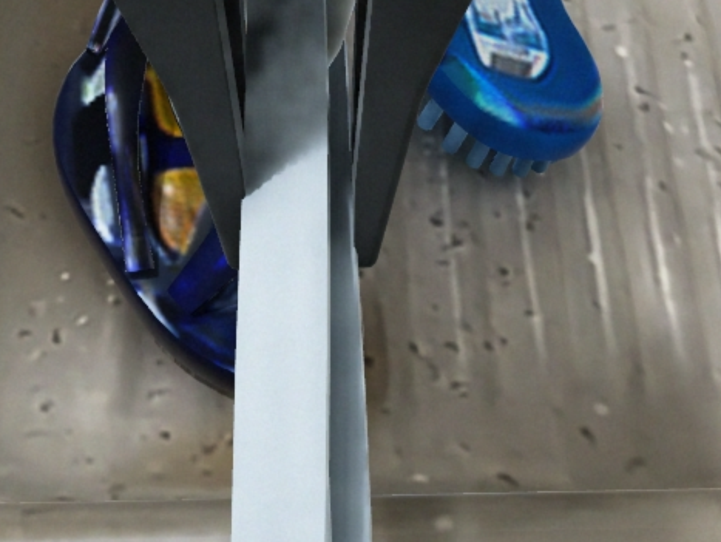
In camera coordinates, the point at (308, 484) has a depth of 12.7 cm.
Out of the point at (84, 70) and the point at (300, 332), closest to the camera is the point at (300, 332).
The distance between the camera and the point at (20, 272) comes out to 30.7 cm.
The scene depth at the point at (470, 42) is 33.5 cm.
The point at (419, 359) is at a depth of 31.9 cm.
In the real scene, the point at (470, 42) and the point at (20, 272) are separated by 14.9 cm, point to point.
